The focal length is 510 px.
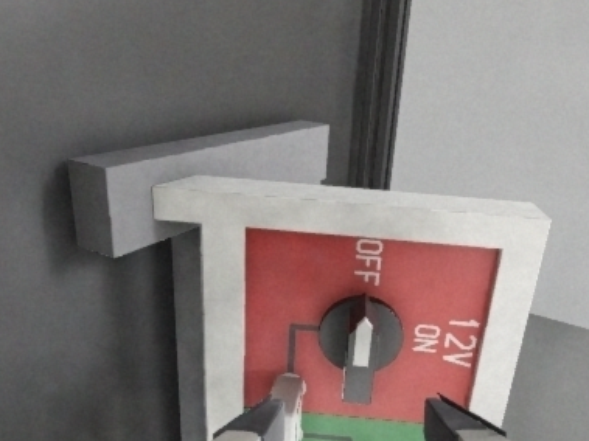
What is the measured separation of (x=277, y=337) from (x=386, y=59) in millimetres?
212

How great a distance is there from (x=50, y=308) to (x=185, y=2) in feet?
0.403

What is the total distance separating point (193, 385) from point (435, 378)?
0.110 meters

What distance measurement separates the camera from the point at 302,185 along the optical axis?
18.9 cm

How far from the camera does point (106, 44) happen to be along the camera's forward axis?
0.178 m

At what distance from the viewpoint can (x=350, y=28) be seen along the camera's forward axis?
319mm

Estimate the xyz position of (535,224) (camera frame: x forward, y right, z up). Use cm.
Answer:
(16.5, 8.1, -0.2)

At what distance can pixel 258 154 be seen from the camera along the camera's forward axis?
0.748ft

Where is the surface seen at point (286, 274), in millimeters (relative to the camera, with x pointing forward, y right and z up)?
(187, -2, -20)

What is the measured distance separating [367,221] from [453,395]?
0.268ft

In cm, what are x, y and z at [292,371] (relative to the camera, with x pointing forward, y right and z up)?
(20.0, 0.0, -6.1)

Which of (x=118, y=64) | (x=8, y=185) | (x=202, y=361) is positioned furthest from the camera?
(x=202, y=361)

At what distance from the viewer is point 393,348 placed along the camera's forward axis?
187 mm

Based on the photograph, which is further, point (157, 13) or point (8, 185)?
point (157, 13)

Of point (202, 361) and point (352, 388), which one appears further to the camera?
point (202, 361)

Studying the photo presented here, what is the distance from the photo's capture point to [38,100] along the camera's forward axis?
0.162m

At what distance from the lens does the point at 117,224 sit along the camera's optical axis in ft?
0.556

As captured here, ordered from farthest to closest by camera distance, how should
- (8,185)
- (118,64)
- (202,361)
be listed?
(202,361), (118,64), (8,185)

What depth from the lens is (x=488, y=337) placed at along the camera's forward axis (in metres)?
0.180

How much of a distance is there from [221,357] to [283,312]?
3.1cm

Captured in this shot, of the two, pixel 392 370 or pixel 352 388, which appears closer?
pixel 352 388

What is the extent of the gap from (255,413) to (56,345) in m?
0.094

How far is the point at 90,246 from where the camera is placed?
17.6cm
